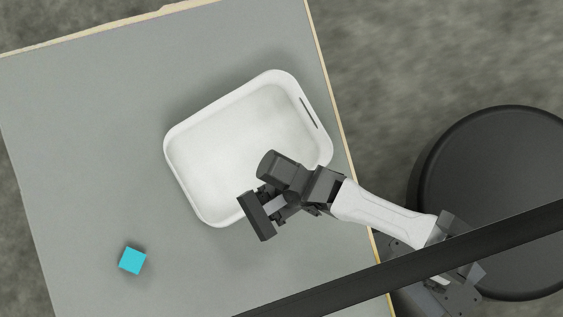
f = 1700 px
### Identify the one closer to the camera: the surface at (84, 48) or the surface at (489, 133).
The surface at (84, 48)

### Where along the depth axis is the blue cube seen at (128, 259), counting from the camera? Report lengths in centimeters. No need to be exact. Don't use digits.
Three hundred thirteen centimetres

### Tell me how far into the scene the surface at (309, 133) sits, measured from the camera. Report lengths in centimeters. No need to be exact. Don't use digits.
Three hundred twenty-two centimetres

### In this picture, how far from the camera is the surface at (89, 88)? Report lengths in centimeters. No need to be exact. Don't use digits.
Three hundred eighteen centimetres

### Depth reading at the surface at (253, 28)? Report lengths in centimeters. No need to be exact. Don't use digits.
Three hundred twenty-three centimetres

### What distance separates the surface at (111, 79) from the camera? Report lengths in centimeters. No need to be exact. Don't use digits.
Three hundred nineteen centimetres

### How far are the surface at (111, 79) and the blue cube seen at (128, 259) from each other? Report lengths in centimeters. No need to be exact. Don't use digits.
Thirty-four centimetres

